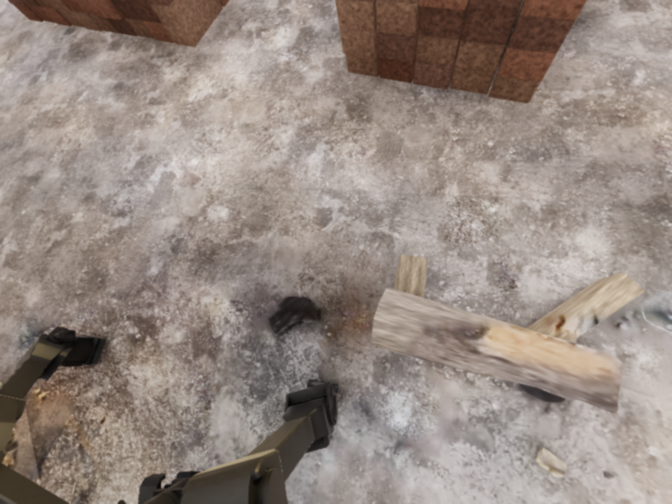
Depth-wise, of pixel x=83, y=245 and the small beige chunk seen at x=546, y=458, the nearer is the small beige chunk seen at x=546, y=458.
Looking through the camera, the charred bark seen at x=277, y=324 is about sixty-six centimetres away.
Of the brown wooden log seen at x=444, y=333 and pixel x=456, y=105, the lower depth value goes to the brown wooden log seen at x=444, y=333.
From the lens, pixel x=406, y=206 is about seventy-two centimetres away.
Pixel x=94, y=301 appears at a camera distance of seventy-nine centimetres.
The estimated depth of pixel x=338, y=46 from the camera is ninety-five centimetres.
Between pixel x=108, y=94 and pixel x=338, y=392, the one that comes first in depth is pixel x=338, y=392.
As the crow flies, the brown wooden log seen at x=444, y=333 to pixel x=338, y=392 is twenty-eight centimetres.
